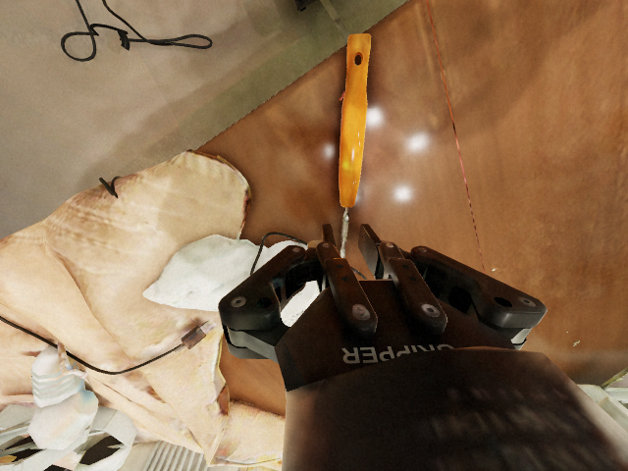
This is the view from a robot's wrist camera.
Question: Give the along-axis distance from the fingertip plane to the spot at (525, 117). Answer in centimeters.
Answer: About 1.0 cm, forward only.

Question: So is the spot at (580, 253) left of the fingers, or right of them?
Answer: Right, I think.

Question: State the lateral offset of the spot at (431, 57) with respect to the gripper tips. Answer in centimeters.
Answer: It comes to 5.1 cm to the right.

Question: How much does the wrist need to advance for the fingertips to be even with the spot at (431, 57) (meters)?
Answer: About 0.011 m, forward only.

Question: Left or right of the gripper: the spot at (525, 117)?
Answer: That's right.

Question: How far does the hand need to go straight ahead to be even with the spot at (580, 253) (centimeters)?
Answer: 0.9 cm along the approach axis.

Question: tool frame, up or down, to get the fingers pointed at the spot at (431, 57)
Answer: Move the gripper up.

